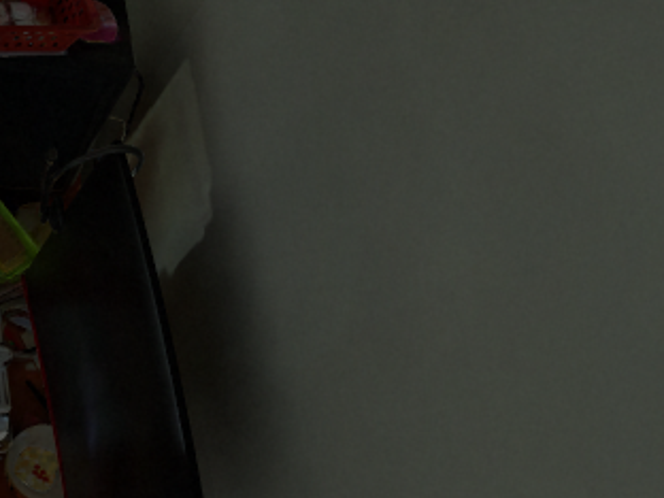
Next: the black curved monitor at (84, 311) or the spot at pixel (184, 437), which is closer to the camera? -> spot at pixel (184, 437)
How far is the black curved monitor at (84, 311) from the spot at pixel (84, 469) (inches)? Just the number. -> 7.8
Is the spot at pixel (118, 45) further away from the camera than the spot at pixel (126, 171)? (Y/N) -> Y
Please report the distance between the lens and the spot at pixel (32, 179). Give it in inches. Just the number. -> 39.9
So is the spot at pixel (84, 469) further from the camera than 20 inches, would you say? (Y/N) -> Y
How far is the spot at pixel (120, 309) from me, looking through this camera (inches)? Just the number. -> 27.2
